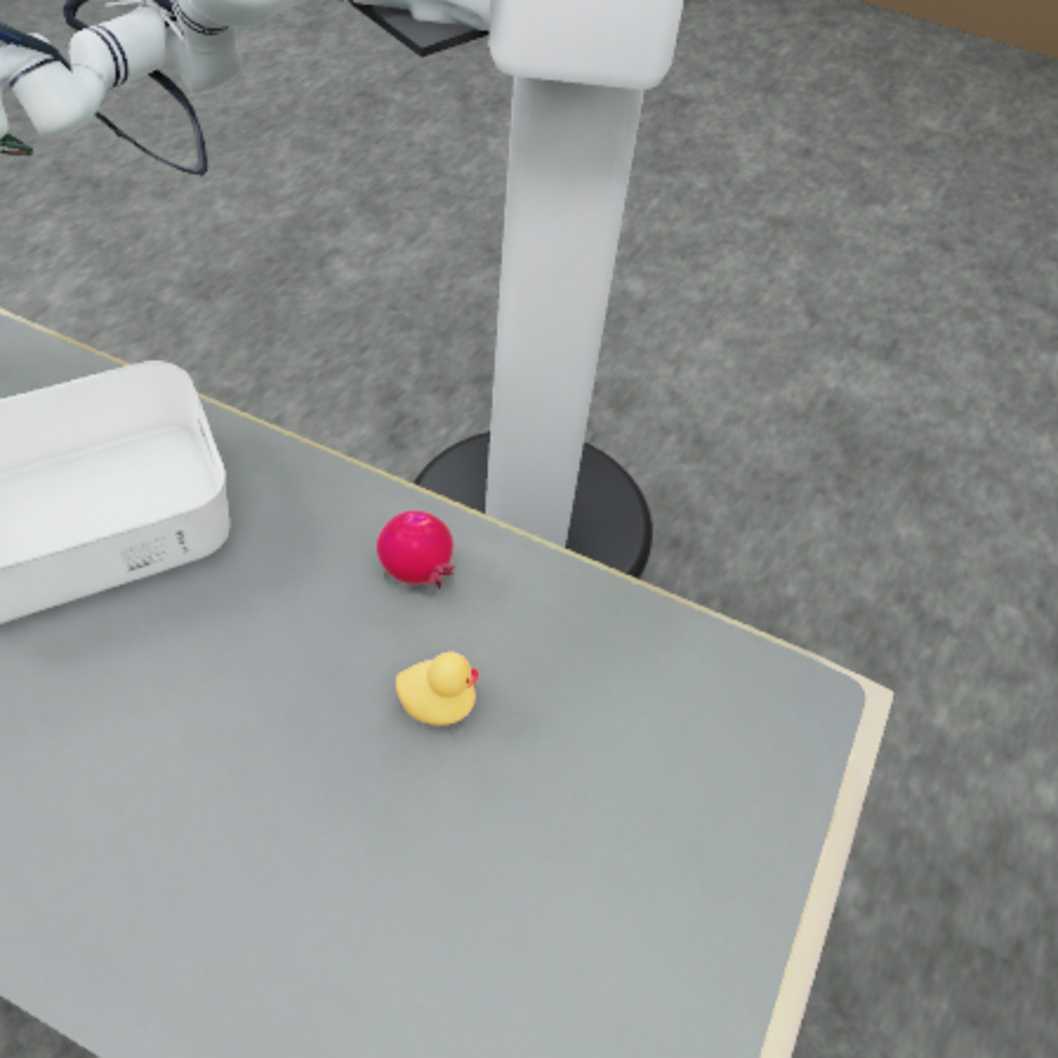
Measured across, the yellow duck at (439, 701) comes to 2.9 inches.
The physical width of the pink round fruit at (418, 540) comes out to 2.9 inches.
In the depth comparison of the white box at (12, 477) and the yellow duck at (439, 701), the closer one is the yellow duck.
